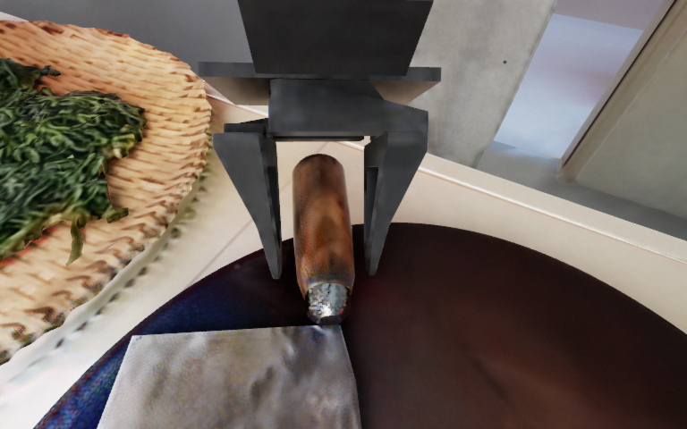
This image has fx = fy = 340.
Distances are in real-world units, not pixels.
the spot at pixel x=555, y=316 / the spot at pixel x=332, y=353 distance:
129 mm
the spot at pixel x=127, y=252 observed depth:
230 mm
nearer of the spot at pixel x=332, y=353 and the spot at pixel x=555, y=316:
The spot at pixel x=332, y=353
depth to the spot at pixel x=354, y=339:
175 mm
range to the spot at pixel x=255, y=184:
149 mm
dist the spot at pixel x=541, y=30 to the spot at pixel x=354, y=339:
403 mm
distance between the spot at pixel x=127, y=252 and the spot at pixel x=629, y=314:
316 mm
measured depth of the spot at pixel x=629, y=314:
193 mm
